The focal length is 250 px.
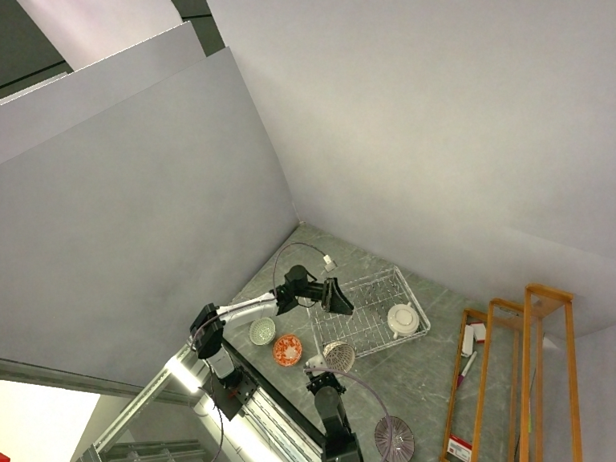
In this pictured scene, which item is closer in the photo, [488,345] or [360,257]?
[488,345]

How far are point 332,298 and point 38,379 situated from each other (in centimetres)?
88.1

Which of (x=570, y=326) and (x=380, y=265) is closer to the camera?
(x=570, y=326)

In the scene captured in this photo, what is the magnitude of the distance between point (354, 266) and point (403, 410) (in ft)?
1.864

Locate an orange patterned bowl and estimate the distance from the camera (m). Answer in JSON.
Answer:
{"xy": [281, 354], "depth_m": 0.981}

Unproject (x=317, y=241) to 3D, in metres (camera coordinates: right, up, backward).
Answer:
(0.050, -0.054, -1.326)

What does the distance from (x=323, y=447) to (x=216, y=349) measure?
0.358 metres

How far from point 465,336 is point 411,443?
15.49 inches

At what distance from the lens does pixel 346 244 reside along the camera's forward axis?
1.277 metres

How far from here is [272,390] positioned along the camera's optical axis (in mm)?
940

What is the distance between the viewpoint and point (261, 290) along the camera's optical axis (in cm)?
120.3

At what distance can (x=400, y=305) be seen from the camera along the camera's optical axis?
0.945 metres

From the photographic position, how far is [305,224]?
4.635ft

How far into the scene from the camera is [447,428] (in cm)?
75.3

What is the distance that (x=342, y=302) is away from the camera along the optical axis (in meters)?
0.772

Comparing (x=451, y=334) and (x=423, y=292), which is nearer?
(x=451, y=334)

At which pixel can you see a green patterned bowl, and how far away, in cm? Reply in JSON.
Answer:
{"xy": [267, 330], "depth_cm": 106.3}

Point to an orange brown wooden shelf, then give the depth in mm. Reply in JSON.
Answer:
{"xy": [523, 362], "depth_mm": 604}

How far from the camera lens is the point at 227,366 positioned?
0.827 meters

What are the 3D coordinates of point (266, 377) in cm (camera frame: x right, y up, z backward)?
(-16.1, -57.0, -96.1)
